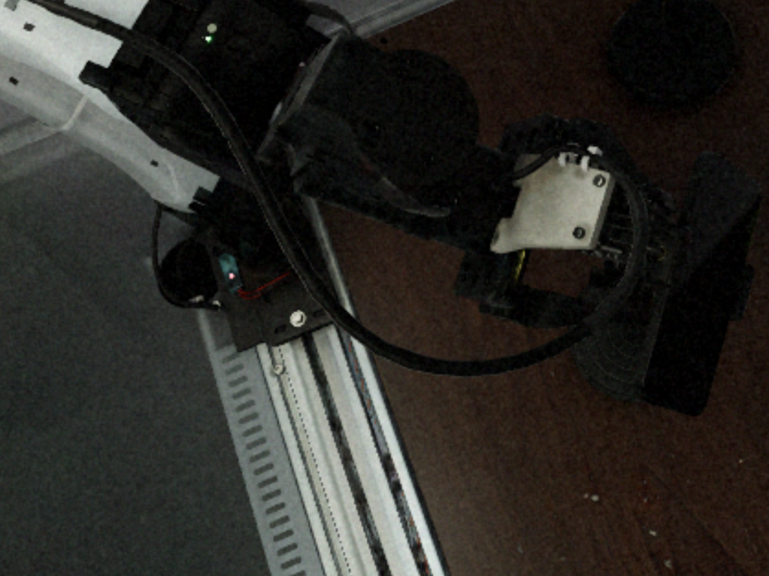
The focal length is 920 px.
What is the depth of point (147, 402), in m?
0.79
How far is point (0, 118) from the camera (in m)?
0.88
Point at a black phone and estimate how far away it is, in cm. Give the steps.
Location: (689, 323)
Edge pixels: (665, 408), (734, 163)
Apparent span = sqrt((734 - 665)^2 + (408 - 163)^2) = 255 px
Physical span ≈ 14.8 cm
Distance = focal length * physical span / apparent span = 920 * 14.8 / 255 = 53.4 cm
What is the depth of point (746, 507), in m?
0.70
